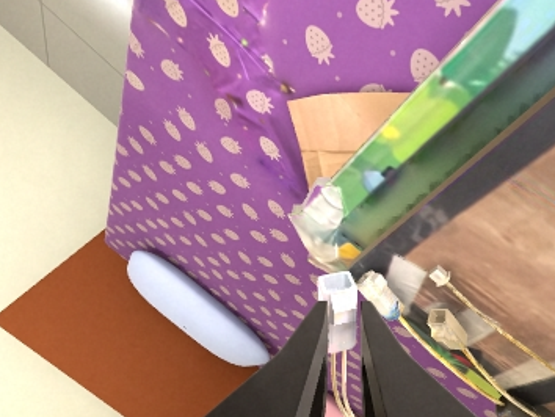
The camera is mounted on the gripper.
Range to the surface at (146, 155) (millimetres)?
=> Measured from the camera, the surface at (146, 155) is 936 mm away.
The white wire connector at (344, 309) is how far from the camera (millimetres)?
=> The camera's distance to the white wire connector at (344, 309) comes out to 106 mm.
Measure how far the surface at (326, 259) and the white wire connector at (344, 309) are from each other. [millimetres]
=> The Euclidean distance from the surface at (326, 259) to the white wire connector at (344, 309) measures 157 mm.
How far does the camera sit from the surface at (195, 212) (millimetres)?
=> The depth at the surface at (195, 212) is 992 mm.
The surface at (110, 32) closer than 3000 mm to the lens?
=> Yes
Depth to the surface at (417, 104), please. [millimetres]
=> In this image, the depth of the surface at (417, 104) is roughly 148 mm.
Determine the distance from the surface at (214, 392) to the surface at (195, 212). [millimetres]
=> A straight line from the surface at (214, 392) to the surface at (195, 212) would be 954 mm long.
